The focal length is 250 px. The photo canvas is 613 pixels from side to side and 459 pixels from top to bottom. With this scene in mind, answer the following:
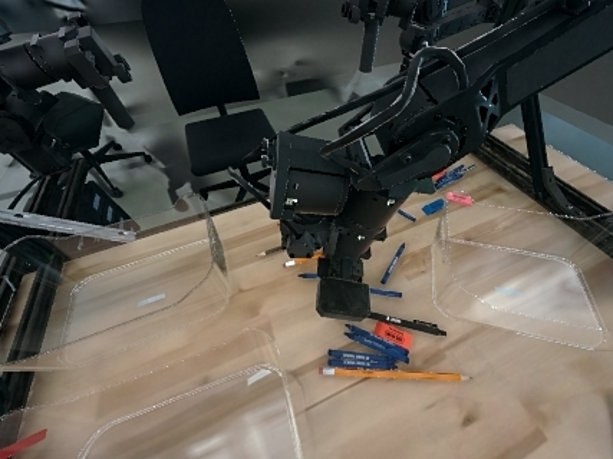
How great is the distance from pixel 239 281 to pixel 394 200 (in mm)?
289

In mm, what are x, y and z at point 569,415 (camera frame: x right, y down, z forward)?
(301, 213, 252)

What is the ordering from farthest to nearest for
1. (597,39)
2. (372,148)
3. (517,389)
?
(372,148), (517,389), (597,39)

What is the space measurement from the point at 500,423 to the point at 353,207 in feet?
0.977

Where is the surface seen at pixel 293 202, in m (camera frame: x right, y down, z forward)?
(-0.009, -0.022, 0.205)

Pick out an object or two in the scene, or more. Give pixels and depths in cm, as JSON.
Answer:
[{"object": "blue crayon", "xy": [396, 356], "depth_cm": 30.4}, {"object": "black pen", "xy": [422, 329], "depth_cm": 31.8}, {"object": "clear bin", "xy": [122, 307], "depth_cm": 39.3}, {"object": "orange pencil", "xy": [454, 377], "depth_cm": 28.2}]

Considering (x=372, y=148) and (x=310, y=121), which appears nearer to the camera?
(x=310, y=121)

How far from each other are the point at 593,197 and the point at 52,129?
2.367 metres

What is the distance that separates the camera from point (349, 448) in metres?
0.263

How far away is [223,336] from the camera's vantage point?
35.3 cm

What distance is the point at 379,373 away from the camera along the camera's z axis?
0.295 meters

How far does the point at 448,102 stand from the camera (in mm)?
141

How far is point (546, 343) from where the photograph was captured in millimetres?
297

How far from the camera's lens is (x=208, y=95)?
147.8 centimetres

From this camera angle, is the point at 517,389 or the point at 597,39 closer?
the point at 597,39

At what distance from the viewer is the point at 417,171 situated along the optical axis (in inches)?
6.44

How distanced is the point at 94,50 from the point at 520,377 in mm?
806

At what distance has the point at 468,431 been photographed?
25.7cm
